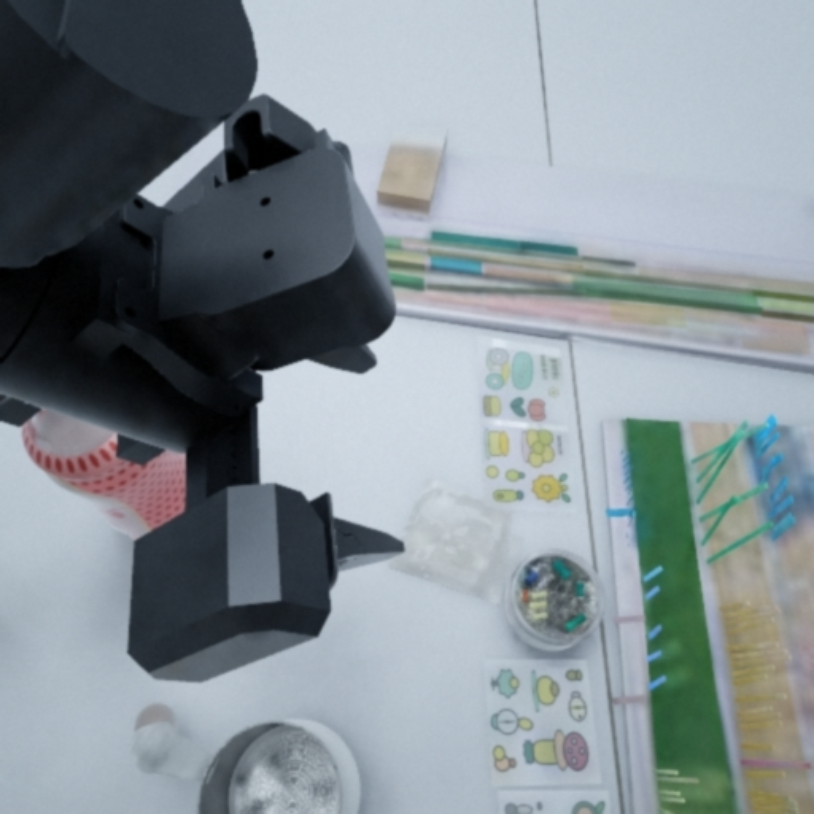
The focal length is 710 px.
the small block at pixel (x=407, y=180) breadth:
5.0 cm
the cartoon sticker sheet at pixel (x=511, y=406) width estimate:
6.7 cm
depth order the translucent packet at pixel (x=450, y=547) vs the small block at pixel (x=407, y=180) - farther:
the small block
